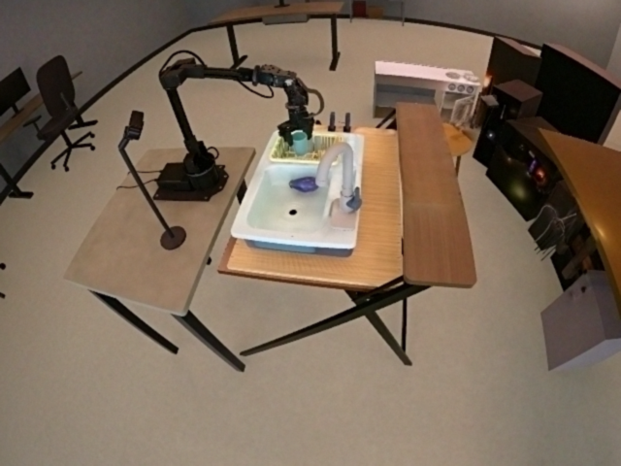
In the actual world, the teal cup at (300, 143) is how far from the yellow dish rack at (277, 159)? Use centimeters.
The real-world distance between the teal cup at (300, 143) and the yellow dish rack at (277, 159) is approximately 7.2cm.
In the actual world, the purple eggplant at (310, 184) is how far from the faucet spout at (330, 155)? Use centimeters.
The real-world distance between the purple eggplant at (310, 184) and the faucet spout at (330, 155) is approximately 25.3cm.
In the actual world, the surface at (393, 76) is how far from the surface at (359, 178)? Use centimeters.
The real-world distance between the surface at (393, 76) and the surface at (359, 178) is approximately 180.9cm.
In the actual world, the surface at (406, 109) is how far from the surface at (377, 104)? Use centimeters.
The real-world distance between the surface at (406, 109) and the surface at (377, 104) is approximately 160.0cm.
In the actual world, the surface at (220, 266) is how far from the surface at (438, 198)? Use centimeters.
The real-world distance between the surface at (220, 266) and the surface at (438, 198) is approximately 51.5cm.
Which is farther out, the surface at (393, 76) or the surface at (438, 198)?
Checking the surface at (393, 76) against the surface at (438, 198), the farther from the camera turns out to be the surface at (393, 76).
The teal cup at (300, 143): more than 100cm from the lens or not? (yes/no)
No
